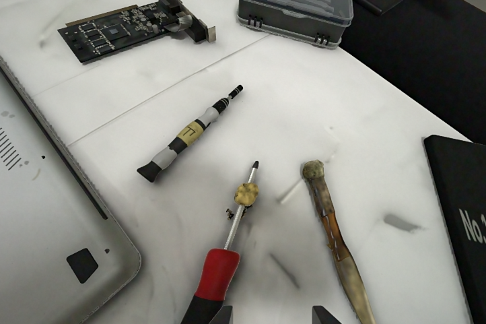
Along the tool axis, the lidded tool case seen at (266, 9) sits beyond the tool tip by 17.8 cm.
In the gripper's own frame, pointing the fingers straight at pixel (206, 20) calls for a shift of 7.8 cm left and 26.7 cm up.
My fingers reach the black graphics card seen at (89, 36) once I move 20.4 cm left, 21.3 cm up and 14.6 cm forward.
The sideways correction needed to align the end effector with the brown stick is 7.1 cm right.
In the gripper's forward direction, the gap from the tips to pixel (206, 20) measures 19.6 cm.
